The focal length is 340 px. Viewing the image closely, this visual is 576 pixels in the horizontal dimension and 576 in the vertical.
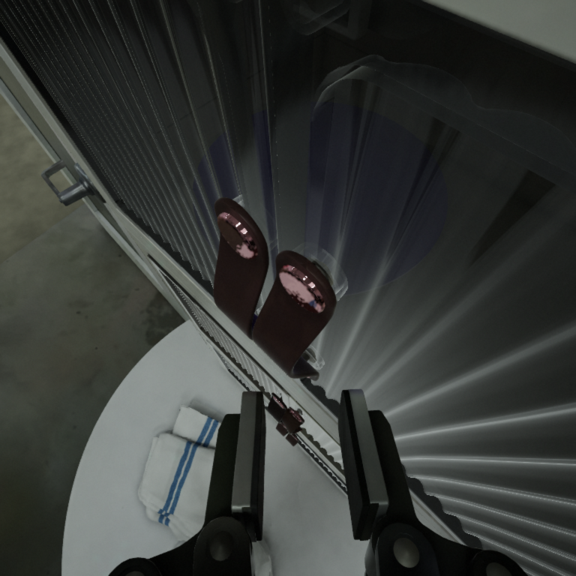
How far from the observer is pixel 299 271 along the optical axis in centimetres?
8.1

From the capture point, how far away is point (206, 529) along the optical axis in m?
0.077

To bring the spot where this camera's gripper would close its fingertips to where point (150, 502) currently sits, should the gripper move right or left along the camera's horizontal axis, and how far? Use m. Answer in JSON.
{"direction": "left", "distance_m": 0.271}

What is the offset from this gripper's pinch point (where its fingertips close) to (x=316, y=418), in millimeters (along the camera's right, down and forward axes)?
(16, 57, 134)

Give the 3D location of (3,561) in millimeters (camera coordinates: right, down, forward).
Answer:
(-1023, 983, 1217)

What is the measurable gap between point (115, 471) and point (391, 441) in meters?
0.789

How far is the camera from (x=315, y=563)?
24.74 inches

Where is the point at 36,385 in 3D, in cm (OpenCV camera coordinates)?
(-111.8, 43.1, 150.4)

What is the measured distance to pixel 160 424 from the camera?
741mm

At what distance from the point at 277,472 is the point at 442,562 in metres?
0.702

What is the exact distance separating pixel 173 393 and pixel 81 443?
94.8cm

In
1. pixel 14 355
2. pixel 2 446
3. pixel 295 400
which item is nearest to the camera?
pixel 295 400

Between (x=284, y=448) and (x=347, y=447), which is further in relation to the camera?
(x=284, y=448)

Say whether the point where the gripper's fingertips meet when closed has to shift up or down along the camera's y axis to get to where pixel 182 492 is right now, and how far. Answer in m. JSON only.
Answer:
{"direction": "down", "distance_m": 0.350}

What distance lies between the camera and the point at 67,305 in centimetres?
168.2

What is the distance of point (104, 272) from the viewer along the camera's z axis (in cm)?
177.0

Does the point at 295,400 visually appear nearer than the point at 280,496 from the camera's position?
Yes

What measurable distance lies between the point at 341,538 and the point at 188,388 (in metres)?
0.433

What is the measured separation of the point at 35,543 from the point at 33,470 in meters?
0.251

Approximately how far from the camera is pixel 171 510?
63.8 cm

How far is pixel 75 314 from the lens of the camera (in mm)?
1660

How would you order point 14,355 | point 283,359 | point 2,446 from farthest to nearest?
point 14,355 > point 2,446 > point 283,359

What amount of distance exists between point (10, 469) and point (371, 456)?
182.6 cm

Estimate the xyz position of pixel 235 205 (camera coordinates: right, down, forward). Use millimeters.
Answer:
(-13, -21, 86)

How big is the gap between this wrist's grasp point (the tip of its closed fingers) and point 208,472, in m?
0.650

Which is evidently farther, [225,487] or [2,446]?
[2,446]

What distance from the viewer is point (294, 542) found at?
64.3cm
